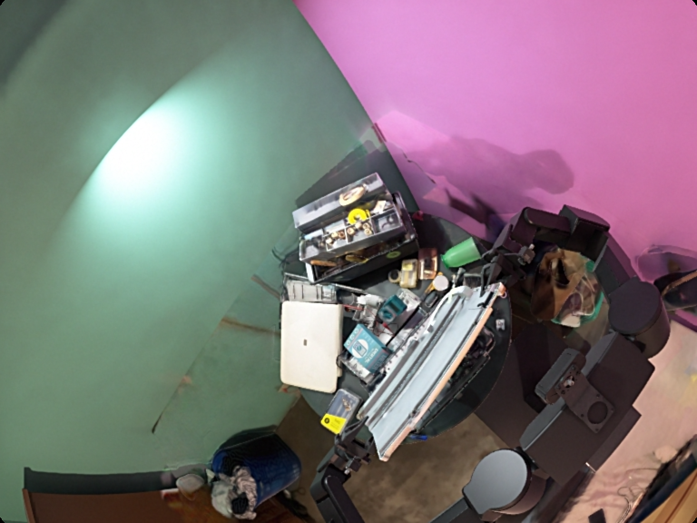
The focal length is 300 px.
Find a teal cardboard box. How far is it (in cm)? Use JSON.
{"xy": [364, 345], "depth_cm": 102.3}
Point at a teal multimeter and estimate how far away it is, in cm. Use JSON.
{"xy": [390, 311], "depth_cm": 99.9}
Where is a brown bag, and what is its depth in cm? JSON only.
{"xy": [546, 298], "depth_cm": 110.2}
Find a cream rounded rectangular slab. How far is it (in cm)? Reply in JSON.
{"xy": [306, 354], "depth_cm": 112.7}
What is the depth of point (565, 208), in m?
0.636
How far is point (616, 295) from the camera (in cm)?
41.6
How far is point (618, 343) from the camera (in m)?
0.345
